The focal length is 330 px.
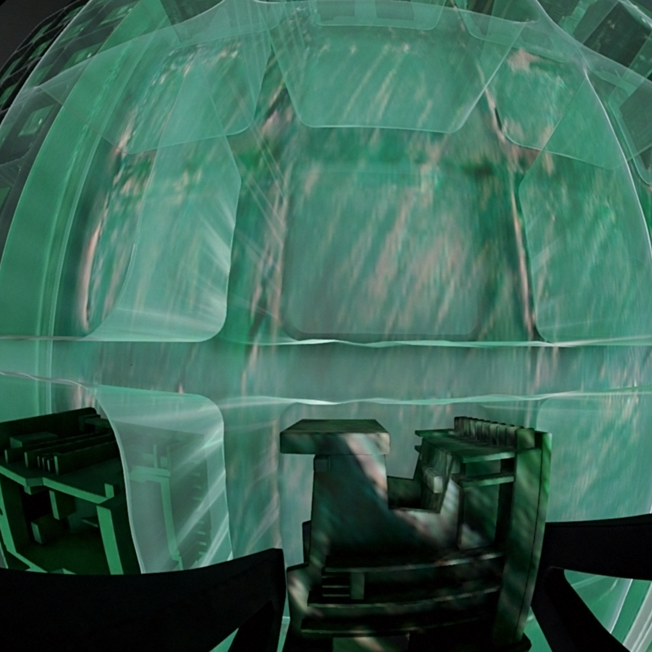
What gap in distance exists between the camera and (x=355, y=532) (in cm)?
5.9

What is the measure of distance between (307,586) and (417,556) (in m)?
0.03

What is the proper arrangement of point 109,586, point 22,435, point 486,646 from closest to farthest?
1. point 109,586
2. point 486,646
3. point 22,435

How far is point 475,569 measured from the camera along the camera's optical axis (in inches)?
2.16

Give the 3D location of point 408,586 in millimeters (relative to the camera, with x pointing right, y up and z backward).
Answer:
(17, -57, -55)

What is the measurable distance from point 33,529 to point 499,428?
0.14 meters

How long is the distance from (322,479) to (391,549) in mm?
22

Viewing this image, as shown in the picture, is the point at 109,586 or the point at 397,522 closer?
the point at 109,586

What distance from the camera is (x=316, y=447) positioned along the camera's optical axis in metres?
0.06

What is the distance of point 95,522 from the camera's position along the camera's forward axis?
7.8 cm

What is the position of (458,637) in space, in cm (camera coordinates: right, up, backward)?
(3.0, -7.5, -5.0)

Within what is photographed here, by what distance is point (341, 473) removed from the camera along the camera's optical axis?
62mm

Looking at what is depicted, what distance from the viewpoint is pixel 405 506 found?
0.09 metres

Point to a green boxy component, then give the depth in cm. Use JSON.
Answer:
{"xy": [458, 528], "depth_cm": 5.7}

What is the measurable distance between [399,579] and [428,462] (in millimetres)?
32

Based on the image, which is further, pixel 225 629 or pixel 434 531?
pixel 434 531

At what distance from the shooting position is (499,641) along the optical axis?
0.04m

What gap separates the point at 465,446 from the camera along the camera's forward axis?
70 mm
